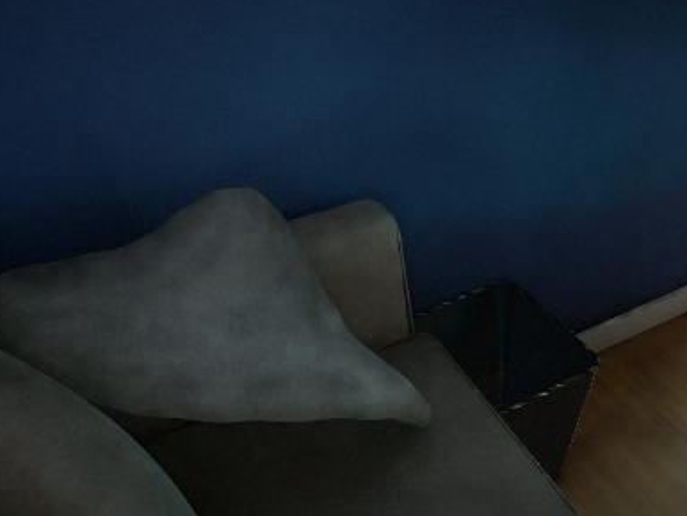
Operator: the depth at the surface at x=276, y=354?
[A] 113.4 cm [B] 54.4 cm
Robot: [B]
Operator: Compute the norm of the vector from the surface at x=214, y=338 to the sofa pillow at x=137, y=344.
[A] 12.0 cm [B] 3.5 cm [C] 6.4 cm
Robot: [C]
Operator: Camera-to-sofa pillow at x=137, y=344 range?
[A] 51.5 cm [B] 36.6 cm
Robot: [A]
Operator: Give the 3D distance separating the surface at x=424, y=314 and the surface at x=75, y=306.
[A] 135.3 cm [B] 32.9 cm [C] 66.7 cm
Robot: [C]
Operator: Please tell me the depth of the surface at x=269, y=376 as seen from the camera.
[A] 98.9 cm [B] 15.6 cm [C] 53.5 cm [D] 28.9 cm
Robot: [C]
